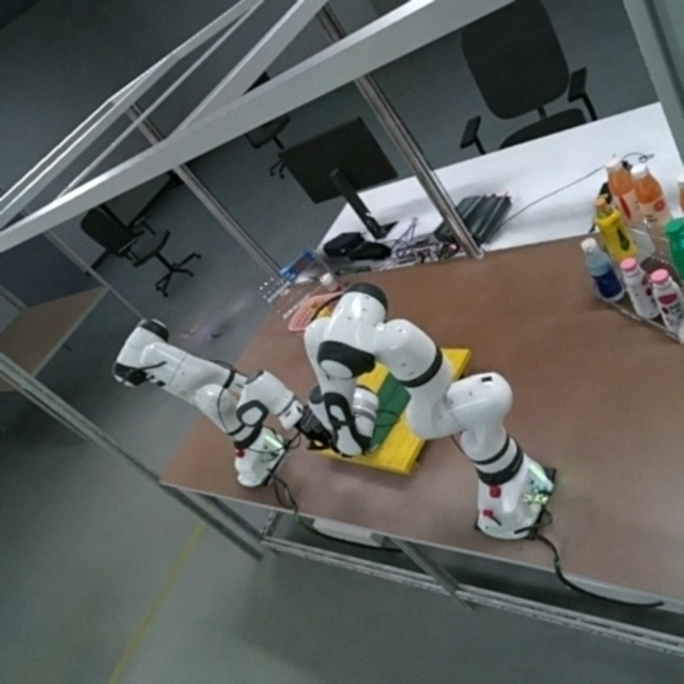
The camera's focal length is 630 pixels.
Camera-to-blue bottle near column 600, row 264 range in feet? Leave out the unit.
5.9
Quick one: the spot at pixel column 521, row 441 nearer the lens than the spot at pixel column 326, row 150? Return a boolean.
true
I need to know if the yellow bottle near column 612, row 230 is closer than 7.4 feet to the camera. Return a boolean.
true
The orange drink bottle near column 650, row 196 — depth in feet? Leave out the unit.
5.3
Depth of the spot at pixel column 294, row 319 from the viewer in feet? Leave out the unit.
8.7
